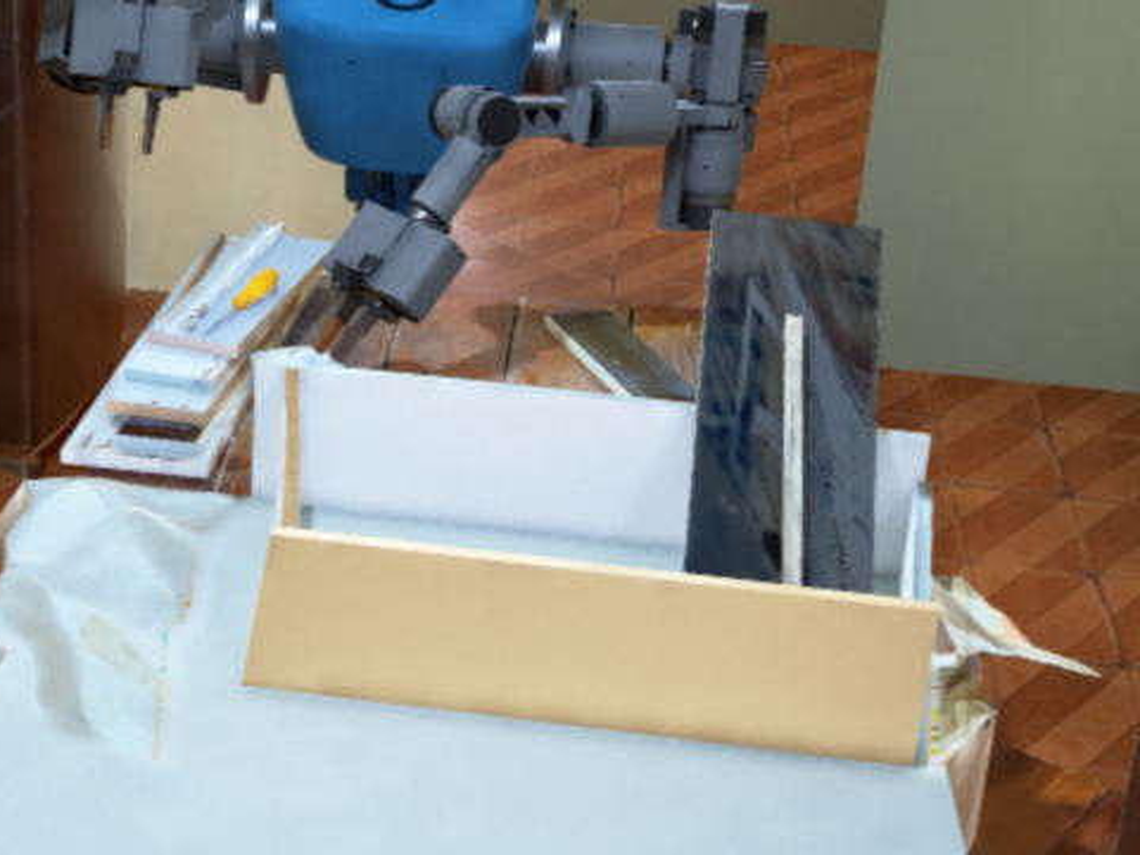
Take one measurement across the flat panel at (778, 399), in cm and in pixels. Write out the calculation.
Physical size ~ 16.3 cm
Endpoints: (698, 393), (875, 408)
Size in pixels = sqrt((875 - 698)**2 + (408 - 393)**2) = 178 px
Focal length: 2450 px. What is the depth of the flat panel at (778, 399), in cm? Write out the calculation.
Distance from the camera = focal length * physical size / size in pixels = 2450 * 16.3 / 178 = 224.4 cm
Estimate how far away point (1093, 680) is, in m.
3.82
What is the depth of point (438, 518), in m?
2.38
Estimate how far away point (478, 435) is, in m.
2.34
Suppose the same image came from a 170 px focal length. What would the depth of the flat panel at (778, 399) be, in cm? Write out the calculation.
Distance from the camera = focal length * physical size / size in pixels = 170 * 16.3 / 178 = 15.6 cm
